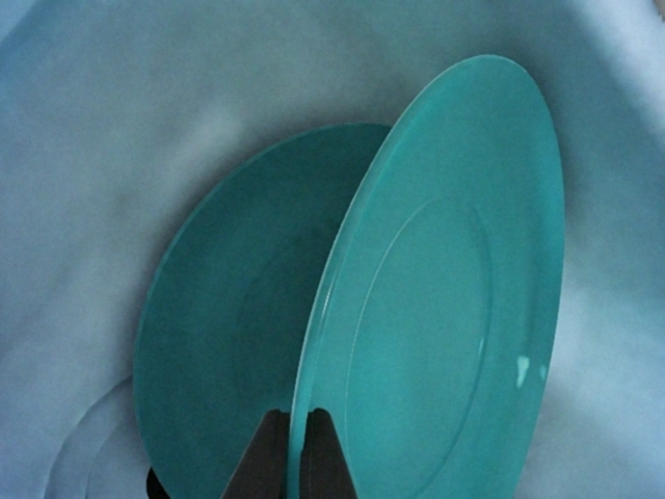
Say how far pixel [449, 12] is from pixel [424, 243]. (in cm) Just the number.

4.2

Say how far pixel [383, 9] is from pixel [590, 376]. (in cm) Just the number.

11.7

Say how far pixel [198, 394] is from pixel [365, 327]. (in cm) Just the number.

5.6

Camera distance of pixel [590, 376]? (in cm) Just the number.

18.5

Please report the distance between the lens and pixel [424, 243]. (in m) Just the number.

0.108

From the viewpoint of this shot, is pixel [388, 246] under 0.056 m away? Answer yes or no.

no

